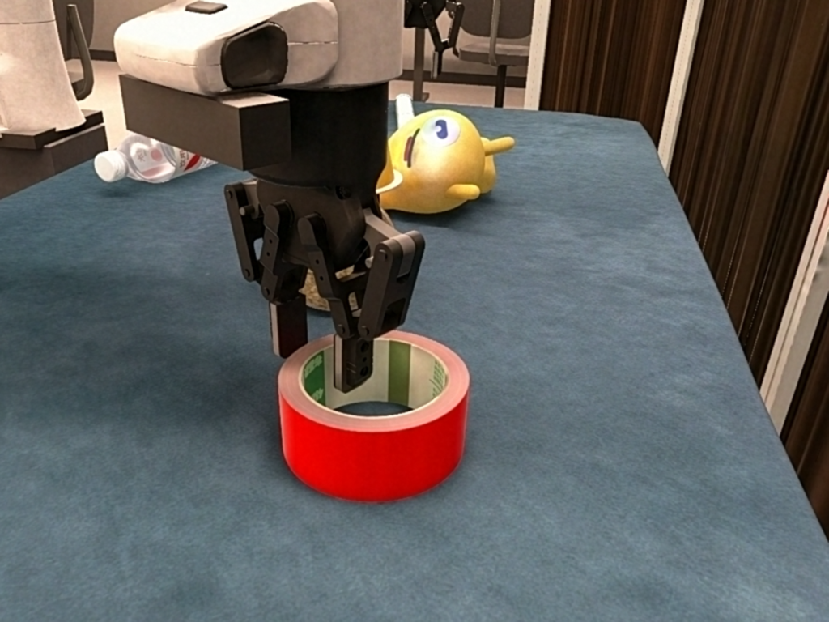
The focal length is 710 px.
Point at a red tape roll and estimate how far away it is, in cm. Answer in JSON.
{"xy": [381, 466], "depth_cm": 35.6}
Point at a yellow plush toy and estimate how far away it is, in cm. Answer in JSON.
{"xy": [457, 161], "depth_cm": 69.9}
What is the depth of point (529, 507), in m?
0.367
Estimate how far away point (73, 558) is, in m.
0.327
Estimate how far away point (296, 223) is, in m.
0.379
